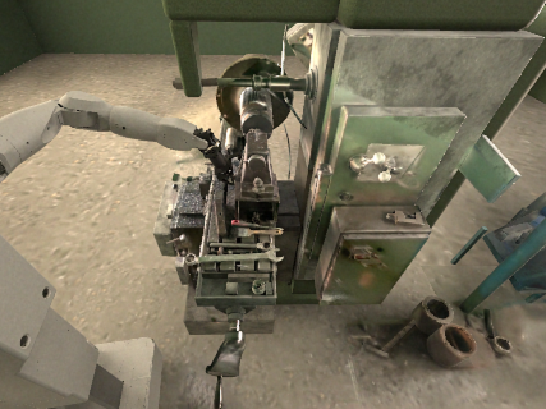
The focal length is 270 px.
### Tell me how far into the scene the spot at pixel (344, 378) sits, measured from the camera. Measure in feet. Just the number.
5.0

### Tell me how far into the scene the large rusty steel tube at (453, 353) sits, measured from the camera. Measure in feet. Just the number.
5.0

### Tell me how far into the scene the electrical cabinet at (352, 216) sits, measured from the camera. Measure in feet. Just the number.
3.5

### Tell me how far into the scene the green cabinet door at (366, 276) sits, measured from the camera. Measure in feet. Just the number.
4.0

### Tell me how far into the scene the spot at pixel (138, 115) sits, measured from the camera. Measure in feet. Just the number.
2.9

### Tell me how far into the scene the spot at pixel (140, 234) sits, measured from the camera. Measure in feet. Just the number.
7.1

